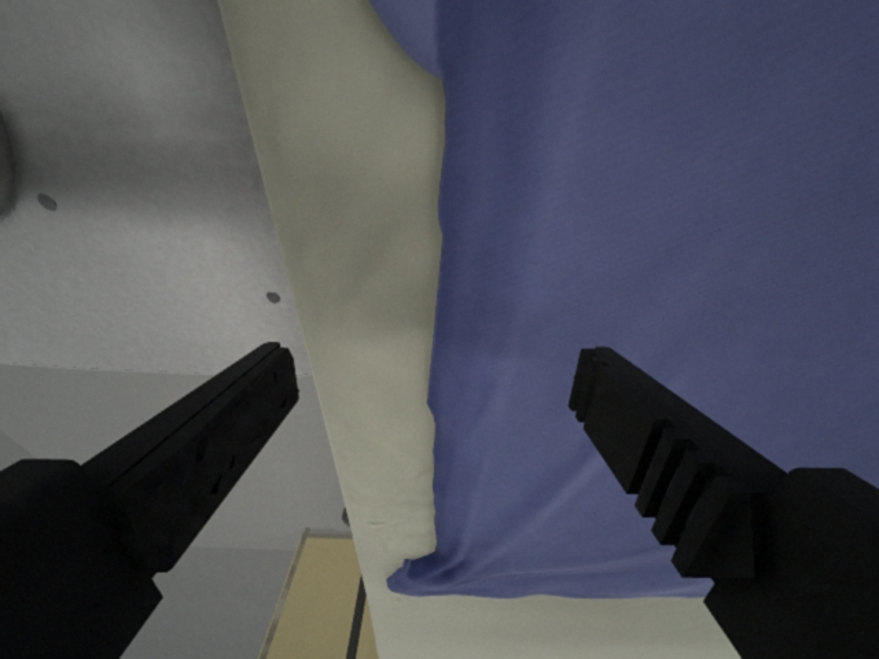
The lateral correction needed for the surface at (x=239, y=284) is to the left.
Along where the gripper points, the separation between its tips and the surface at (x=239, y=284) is 7.7 inches.
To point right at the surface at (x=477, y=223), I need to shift 0.4 inches right and 1.3 inches up.
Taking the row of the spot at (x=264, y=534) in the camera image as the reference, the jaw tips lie above it.
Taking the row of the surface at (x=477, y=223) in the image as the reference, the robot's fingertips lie below it.
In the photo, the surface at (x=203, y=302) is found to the left of the gripper.
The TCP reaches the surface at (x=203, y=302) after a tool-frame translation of 8.8 inches left, 1.7 inches down and 7.9 inches forward.
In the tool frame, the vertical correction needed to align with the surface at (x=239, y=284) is 1.0 inches down.
